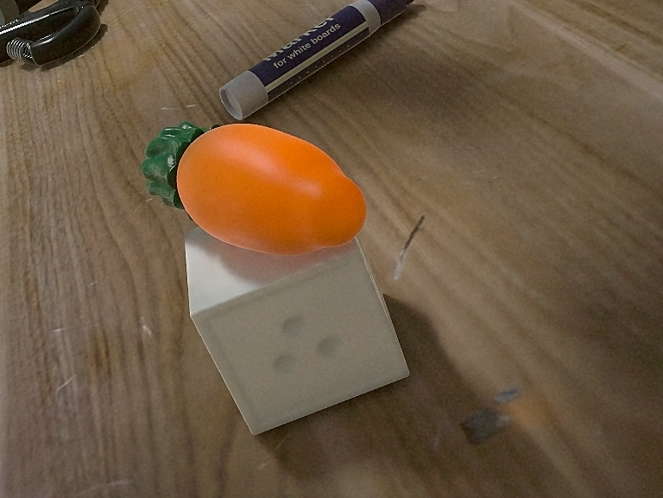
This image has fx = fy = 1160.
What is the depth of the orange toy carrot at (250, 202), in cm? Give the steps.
Actual size ≈ 3.6 cm
Edges: (239, 247), (269, 127)
Size in pixels = √((269 - 239)² + (247 - 127)²) = 124 px
Distance = focal length × actual size / size in pixels = 1160 × 3.6 / 124 = 33.7 cm
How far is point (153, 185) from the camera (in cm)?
37.9
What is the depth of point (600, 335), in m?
0.352
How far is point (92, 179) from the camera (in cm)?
58.1
